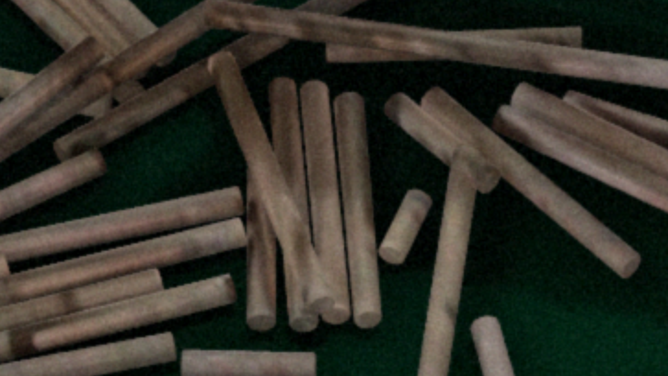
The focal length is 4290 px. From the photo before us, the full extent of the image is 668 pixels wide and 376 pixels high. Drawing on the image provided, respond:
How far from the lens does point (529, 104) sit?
2.270 feet

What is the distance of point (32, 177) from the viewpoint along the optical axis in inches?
27.05

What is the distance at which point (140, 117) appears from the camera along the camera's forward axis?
69.6 cm

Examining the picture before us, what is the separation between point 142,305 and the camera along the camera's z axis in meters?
0.671

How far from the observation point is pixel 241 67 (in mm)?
703

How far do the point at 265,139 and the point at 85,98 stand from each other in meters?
0.031

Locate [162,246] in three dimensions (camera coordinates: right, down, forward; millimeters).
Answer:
(-27, 9, 678)

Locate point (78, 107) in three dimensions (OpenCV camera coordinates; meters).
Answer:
(-0.041, -0.013, 0.693)

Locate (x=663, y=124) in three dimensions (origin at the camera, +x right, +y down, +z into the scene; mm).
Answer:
(53, -10, 691)

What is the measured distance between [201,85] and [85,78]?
0.064ft

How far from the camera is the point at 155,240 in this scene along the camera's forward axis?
2.227 ft

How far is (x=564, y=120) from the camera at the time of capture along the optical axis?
0.690m

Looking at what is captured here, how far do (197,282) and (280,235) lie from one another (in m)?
0.015

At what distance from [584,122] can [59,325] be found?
0.091 meters

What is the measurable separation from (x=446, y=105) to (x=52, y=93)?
6.4 centimetres

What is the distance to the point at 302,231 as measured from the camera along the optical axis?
0.674m

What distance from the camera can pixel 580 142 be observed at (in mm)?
689

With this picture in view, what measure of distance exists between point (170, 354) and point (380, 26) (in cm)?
6.8
